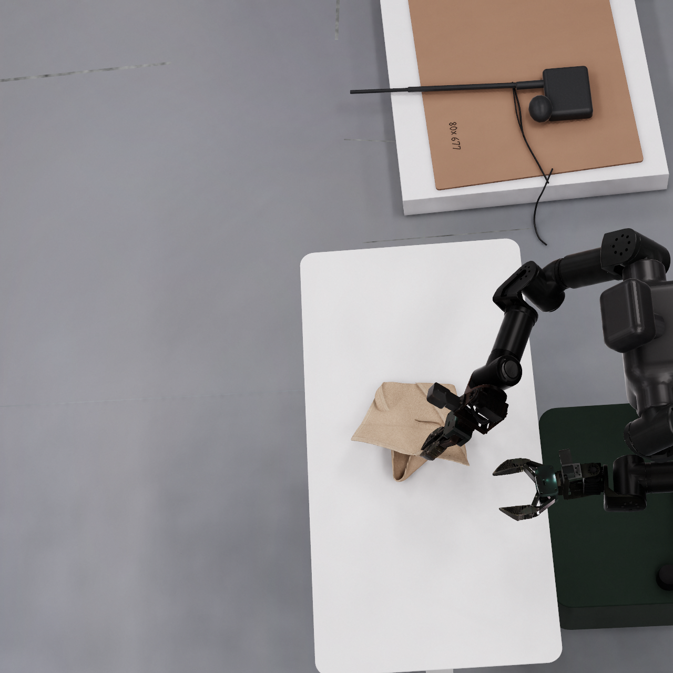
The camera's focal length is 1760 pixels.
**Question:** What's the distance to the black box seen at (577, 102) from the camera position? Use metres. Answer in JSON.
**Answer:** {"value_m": 5.73}

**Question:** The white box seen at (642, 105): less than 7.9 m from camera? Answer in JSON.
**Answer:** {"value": true}

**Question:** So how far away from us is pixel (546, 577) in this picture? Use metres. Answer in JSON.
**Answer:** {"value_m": 4.33}

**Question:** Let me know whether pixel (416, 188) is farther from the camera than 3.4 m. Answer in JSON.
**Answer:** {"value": true}

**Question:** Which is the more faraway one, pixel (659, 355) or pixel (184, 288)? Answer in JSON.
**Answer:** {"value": "pixel (184, 288)"}

